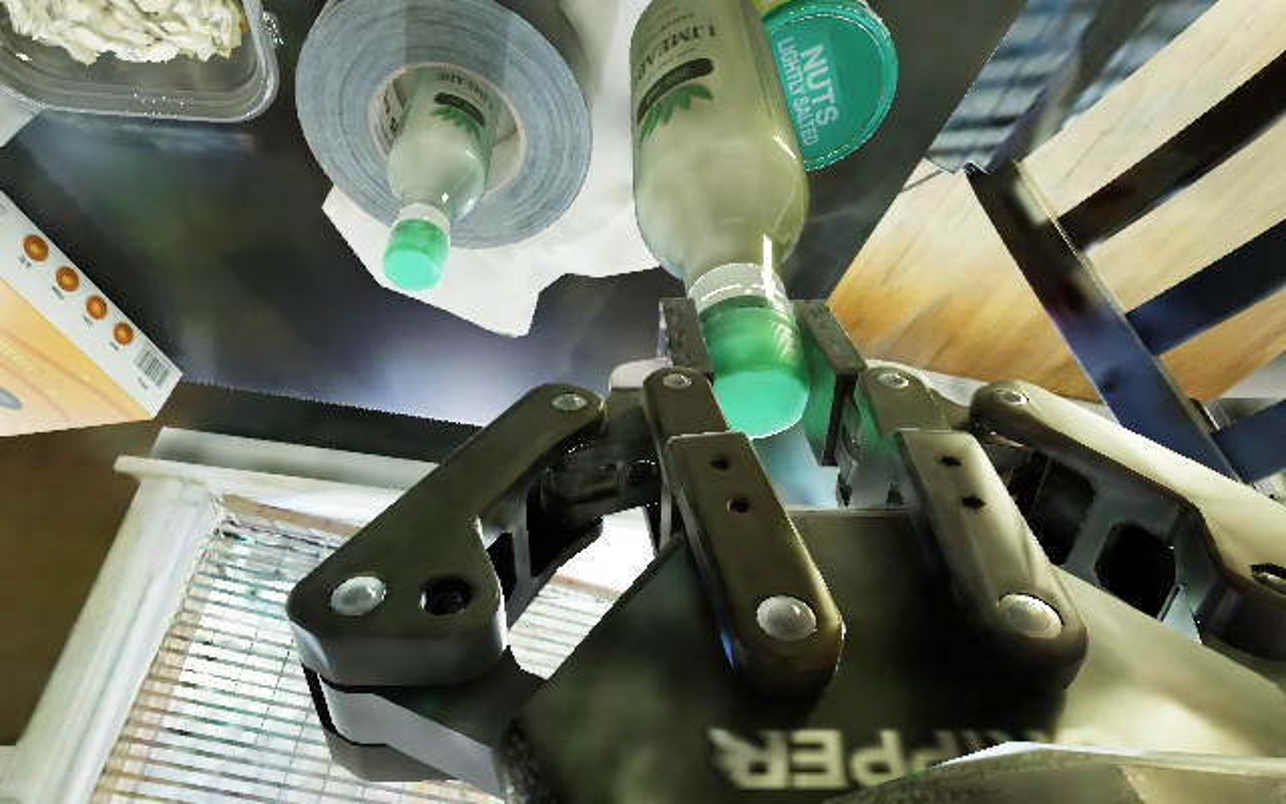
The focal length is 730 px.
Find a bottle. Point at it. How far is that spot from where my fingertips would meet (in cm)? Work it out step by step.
Where the fingertips would meet: pixel (738, 336), depth ≈ 17.1 cm
Bottle: pixel (688, 199), depth ≈ 17.9 cm
Forward = object depth − fingertip depth = 17.9 − 17.1 = 0.8 cm
Right of the fingertips ≈ -1.1 cm
Down from the fingertips ≈ -3.4 cm
Straight-line distance = √(forward² + right² + down²) = √(0.8² + (-1.1)² + (-3.4)²) = 3.7 cm
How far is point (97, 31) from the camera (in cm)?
34.8
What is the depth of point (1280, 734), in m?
0.07
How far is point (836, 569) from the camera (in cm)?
9.0
